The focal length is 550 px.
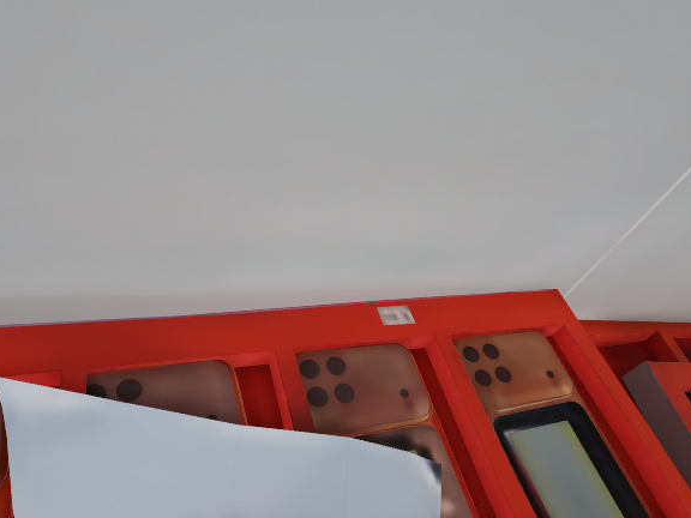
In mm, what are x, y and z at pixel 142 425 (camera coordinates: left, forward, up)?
(87, 234, -71)

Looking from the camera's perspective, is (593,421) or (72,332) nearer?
(72,332)

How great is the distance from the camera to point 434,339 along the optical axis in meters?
0.32

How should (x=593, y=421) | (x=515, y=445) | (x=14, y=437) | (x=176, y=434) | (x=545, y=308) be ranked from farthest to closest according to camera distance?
1. (x=545, y=308)
2. (x=593, y=421)
3. (x=515, y=445)
4. (x=176, y=434)
5. (x=14, y=437)

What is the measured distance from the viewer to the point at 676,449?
377mm

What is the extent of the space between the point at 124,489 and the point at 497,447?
0.18 m

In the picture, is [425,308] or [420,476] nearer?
[420,476]

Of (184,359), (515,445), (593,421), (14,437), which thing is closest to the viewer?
(14,437)

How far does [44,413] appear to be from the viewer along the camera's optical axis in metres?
0.22

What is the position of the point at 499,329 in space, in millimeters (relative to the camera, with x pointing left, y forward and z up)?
(-97, 344, -44)

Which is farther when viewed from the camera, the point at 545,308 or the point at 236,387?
the point at 545,308

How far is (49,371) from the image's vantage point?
24.1 cm

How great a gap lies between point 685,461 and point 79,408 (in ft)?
1.23

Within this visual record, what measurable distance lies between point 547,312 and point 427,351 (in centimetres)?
9.6

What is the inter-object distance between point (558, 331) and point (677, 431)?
0.11 metres

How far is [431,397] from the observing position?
311 millimetres

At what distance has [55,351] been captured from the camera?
0.25 meters

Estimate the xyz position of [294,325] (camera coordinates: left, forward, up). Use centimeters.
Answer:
(2.8, 29.7, -3.6)

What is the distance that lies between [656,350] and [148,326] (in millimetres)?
435

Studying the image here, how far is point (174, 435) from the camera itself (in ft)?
0.77

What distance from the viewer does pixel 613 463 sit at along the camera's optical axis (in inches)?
12.22

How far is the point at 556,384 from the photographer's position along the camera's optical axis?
0.33 m

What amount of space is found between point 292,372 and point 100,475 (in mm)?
97
